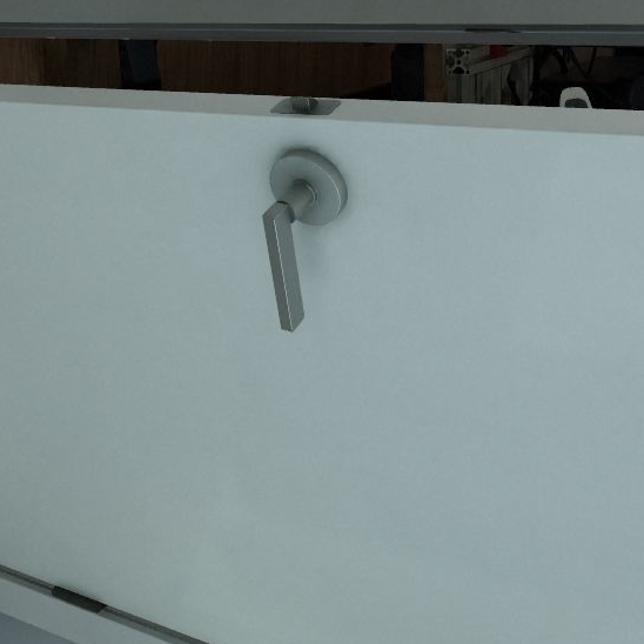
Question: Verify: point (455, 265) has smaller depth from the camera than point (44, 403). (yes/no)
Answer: yes

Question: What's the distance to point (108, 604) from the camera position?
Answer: 158.7 cm

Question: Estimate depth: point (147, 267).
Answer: 106.6 cm

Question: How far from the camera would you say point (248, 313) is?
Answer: 103.2 cm

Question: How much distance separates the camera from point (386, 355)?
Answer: 97.2 cm

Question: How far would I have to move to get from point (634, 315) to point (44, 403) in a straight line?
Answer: 77.7 cm

